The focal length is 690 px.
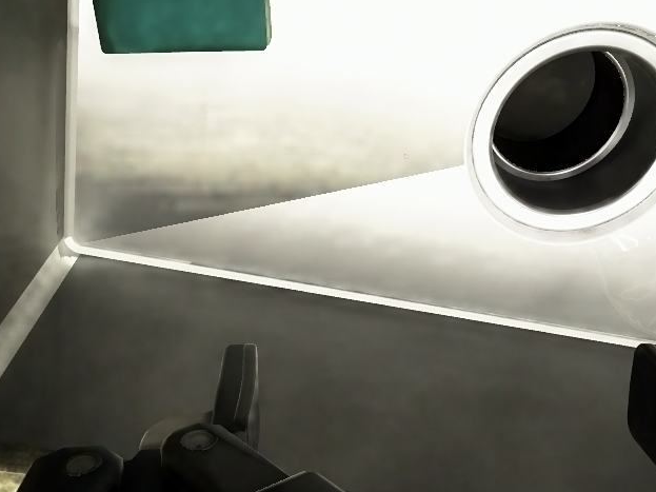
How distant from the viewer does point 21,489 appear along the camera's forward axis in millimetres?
100

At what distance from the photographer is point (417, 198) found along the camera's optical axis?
0.367 meters

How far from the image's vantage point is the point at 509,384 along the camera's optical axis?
0.353m

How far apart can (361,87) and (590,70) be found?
177 millimetres

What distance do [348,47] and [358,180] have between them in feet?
0.227

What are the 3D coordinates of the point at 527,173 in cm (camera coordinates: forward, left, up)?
(41.2, -11.8, 4.3)

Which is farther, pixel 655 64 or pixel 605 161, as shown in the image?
pixel 605 161

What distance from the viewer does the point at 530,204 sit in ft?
1.242

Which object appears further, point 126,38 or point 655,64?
point 655,64

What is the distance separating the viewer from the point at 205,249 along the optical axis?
37.8 centimetres

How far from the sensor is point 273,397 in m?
0.308

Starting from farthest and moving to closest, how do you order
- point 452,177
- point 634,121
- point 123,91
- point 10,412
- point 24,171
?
point 634,121, point 452,177, point 123,91, point 24,171, point 10,412

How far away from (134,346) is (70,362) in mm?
30

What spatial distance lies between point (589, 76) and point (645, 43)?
0.331ft

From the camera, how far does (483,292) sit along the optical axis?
0.394 m

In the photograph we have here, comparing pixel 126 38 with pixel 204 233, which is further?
pixel 204 233

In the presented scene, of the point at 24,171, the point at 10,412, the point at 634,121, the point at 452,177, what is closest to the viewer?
the point at 10,412

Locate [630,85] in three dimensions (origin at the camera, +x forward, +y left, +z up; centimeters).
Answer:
(38.6, -16.8, 8.9)

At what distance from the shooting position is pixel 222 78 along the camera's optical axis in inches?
13.05

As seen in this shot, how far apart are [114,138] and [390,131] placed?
0.138 m

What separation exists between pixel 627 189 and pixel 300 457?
22.8 centimetres

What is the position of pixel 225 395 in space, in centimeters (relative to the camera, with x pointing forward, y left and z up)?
(13.3, 2.0, -2.9)

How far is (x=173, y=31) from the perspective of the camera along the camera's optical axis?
302 millimetres
